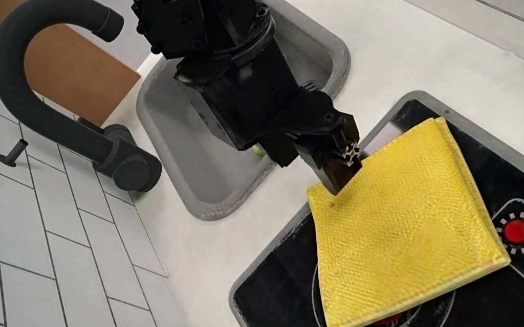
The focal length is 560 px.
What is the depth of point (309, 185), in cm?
39.1
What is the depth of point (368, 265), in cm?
31.4
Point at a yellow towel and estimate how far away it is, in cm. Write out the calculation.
Pixel: (390, 242)
Edges: (317, 261), (477, 187)
Size in pixels = sqrt((477 - 317)^2 + (261 - 187)^2) = 176 px
Actual size: about 10.0 cm
Depth = focal length * actual size / size in pixels = 560 * 10.0 / 176 = 31.8 cm
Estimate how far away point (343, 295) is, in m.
0.315
